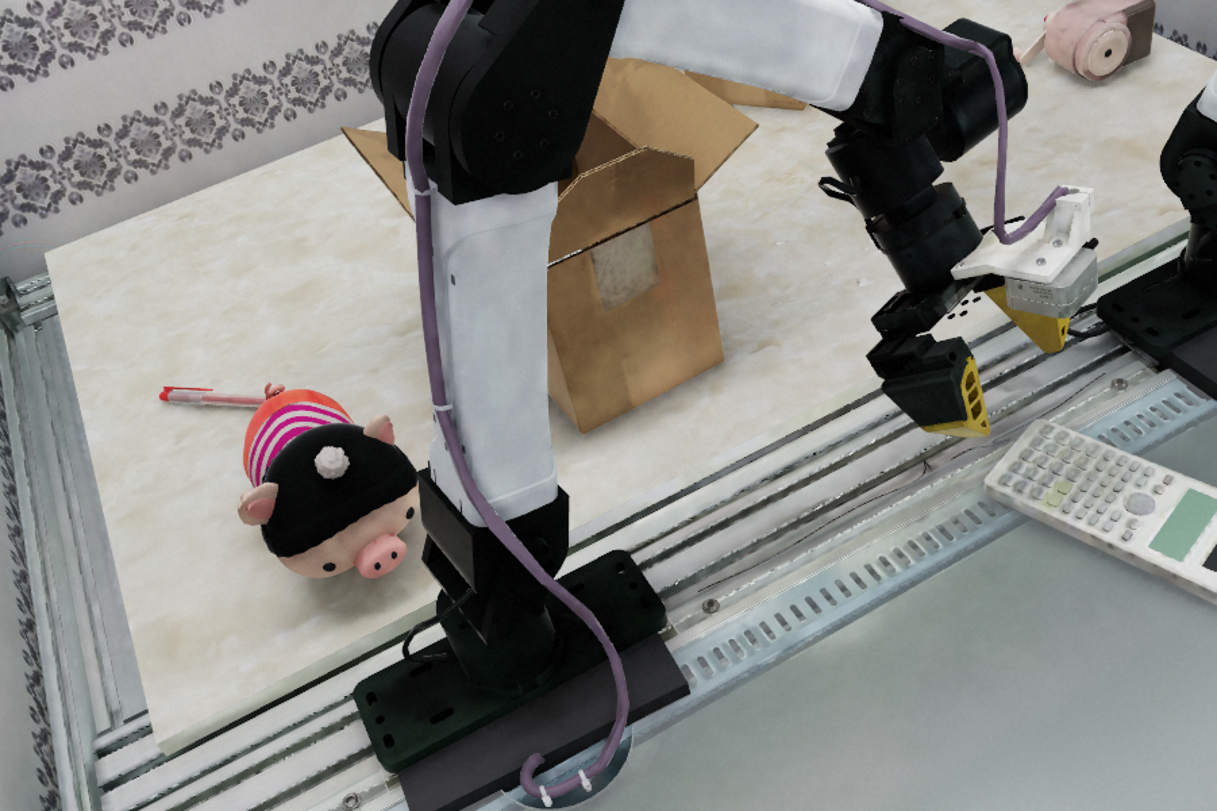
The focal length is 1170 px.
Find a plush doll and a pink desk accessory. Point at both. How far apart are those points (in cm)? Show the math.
Plush doll: at (307, 481), depth ≈ 76.8 cm
Pink desk accessory: at (1115, 45), depth ≈ 112.2 cm
Difference across the image ≈ 77.9 cm
Depth difference = 112.2 − 76.8 = 35.4 cm
Total distance = √(difference across the image² + depth difference²) = √(77.9² + 35.4²) = 85.6 cm
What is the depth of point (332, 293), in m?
1.106
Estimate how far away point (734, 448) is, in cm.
88.1
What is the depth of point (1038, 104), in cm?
114.1
